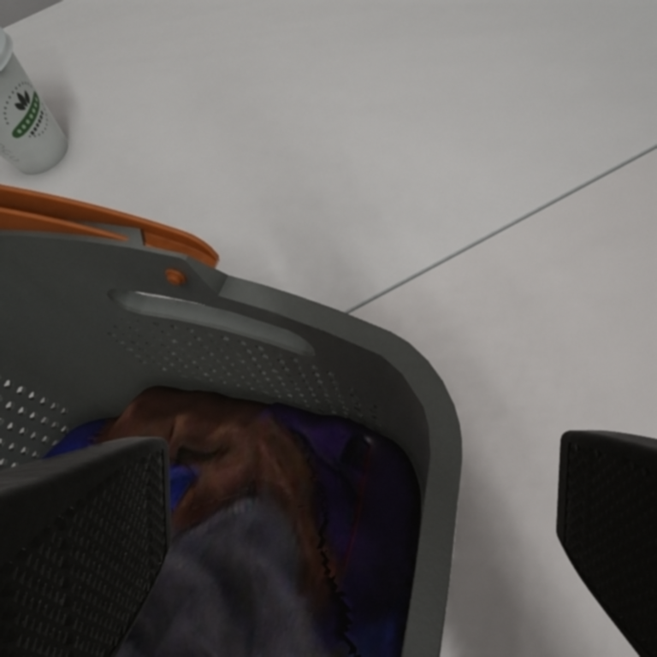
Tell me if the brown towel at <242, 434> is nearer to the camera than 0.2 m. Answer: no
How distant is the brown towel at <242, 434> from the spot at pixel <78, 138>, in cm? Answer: 41.8 cm or so.
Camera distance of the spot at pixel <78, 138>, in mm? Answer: Estimated at 546 mm.
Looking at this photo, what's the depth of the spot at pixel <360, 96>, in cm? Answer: Estimated at 50.4 cm.
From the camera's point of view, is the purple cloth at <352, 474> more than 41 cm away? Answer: no
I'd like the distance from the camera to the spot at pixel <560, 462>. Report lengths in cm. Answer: Close to 9.1 cm.
